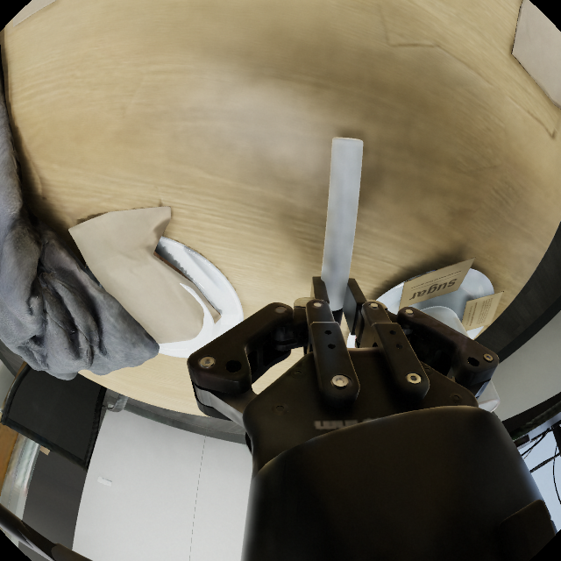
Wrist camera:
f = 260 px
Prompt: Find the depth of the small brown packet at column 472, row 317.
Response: 245 millimetres.

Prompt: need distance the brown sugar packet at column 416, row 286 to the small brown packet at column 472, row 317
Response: 114 millimetres.

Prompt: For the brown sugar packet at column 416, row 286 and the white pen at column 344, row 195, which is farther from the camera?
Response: The brown sugar packet.

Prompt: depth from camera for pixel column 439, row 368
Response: 106 millimetres.

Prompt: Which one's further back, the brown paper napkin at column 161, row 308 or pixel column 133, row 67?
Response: The brown paper napkin at column 161, row 308.

